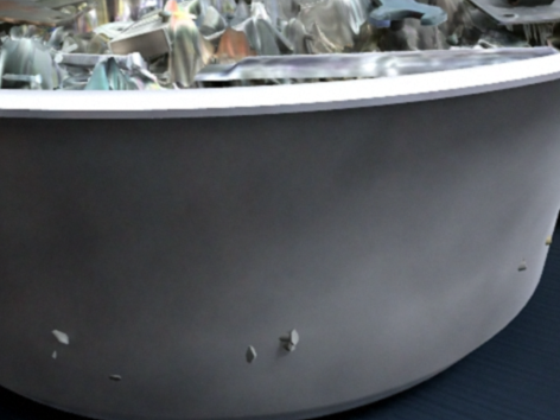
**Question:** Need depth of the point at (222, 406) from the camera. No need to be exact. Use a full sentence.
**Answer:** The distance between the lens and the point at (222, 406) is 16 cm.

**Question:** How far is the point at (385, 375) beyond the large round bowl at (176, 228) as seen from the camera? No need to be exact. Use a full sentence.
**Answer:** Relative to the camera, the point at (385, 375) is deeper than the large round bowl at (176, 228) by 4 cm.

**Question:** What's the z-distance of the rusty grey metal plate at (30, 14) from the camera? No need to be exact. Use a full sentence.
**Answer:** The distance between the lens and the rusty grey metal plate at (30, 14) is 25 cm.

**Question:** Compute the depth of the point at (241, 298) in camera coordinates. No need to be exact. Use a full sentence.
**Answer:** The point at (241, 298) has a depth from the camera of 15 cm.

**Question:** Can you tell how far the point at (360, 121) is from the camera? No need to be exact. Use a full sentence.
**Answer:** Measured from the camera, the point at (360, 121) is 12 cm away.

